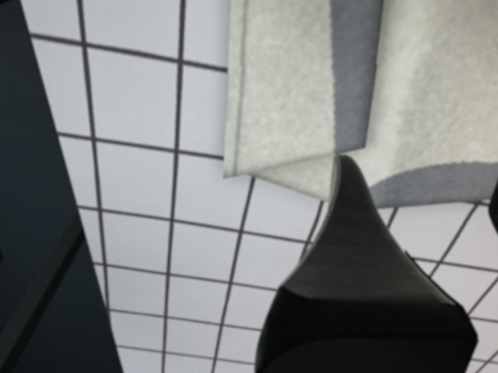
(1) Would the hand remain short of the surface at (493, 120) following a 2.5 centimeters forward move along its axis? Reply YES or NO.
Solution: YES
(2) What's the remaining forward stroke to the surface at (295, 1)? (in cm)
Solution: Still 5.3 centimeters.
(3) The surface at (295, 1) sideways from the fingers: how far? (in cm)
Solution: From here, 3.7 centimeters to the left.
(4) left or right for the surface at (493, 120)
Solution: Pretty sure it's right.
